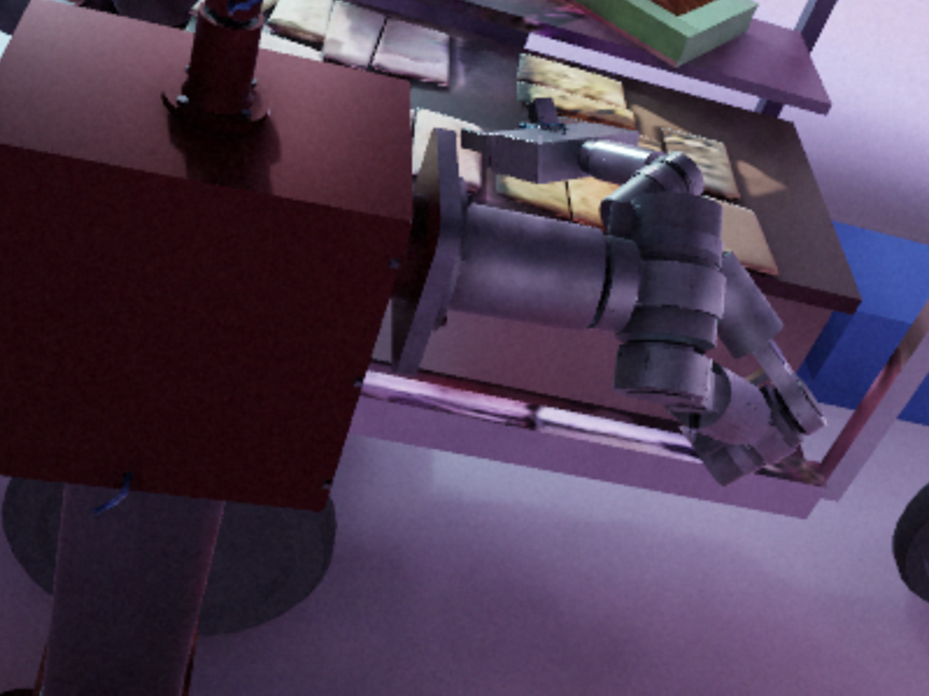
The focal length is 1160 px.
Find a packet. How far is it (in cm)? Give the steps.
Position in the image: (303, 15)
Opposite edges: (277, 3), (330, 17)
Size in pixels = sqrt((330 - 277)**2 + (17 - 3)**2) = 55 px
True size ~ 8.1 cm
Distance from the camera = focal length * true size / size in pixels = 1160 * 8.1 / 55 = 170.8 cm
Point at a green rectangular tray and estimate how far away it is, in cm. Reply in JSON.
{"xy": [711, 17], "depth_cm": 207.2}
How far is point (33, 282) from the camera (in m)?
0.725
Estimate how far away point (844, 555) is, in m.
2.794
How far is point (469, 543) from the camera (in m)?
2.454
